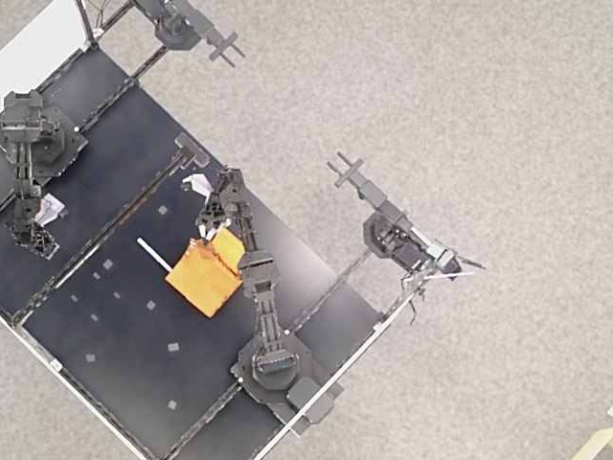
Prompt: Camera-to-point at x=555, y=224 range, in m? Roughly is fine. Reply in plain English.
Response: The distance from the camera to the point at x=555, y=224 comes out to 5.4 metres.

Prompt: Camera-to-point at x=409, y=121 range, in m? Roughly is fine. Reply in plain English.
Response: The camera is separated from the point at x=409, y=121 by 5.4 metres.

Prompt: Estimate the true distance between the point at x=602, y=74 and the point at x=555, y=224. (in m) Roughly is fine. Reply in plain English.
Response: Going straight from the point at x=602, y=74 to the point at x=555, y=224 covers 0.6 metres.

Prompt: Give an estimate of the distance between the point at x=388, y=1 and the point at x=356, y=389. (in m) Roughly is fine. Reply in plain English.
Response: Going straight from the point at x=388, y=1 to the point at x=356, y=389 covers 1.3 metres.

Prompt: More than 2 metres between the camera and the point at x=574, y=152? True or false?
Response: True

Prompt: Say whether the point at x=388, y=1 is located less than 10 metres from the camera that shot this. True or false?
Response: True

